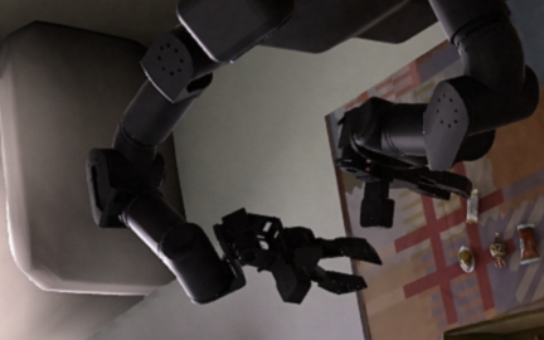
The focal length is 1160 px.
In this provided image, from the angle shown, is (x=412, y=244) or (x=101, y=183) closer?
(x=101, y=183)

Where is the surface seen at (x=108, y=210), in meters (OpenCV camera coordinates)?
(-0.278, 0.070, 1.976)

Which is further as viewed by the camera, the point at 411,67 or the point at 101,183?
the point at 411,67

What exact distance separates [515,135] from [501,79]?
0.52m

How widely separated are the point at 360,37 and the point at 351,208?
1.617ft

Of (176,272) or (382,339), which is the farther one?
(382,339)

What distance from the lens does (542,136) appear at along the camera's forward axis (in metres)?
1.91

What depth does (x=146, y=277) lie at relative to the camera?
3.77 meters

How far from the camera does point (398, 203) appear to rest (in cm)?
215.2

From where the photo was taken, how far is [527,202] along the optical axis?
191.8 centimetres

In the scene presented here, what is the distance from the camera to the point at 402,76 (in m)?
2.18

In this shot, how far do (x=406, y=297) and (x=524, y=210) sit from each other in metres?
0.31

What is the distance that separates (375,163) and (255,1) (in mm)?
414

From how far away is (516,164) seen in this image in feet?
6.38

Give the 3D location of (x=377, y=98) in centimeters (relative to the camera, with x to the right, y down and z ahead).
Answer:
(15.3, -10.4, 169.6)

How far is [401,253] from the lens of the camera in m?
2.13

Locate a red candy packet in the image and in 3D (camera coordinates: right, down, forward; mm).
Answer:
[529, 247], at (419, 126, 1885)

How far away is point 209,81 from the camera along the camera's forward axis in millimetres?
1908
